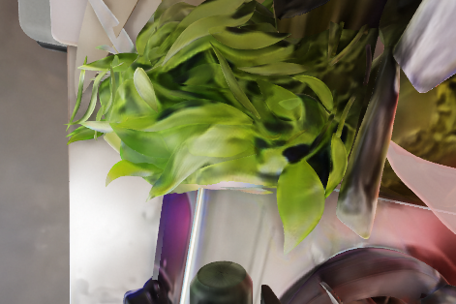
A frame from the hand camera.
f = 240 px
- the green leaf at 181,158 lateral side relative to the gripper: left
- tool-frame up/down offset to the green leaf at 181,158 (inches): 2 up
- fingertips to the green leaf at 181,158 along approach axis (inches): 3
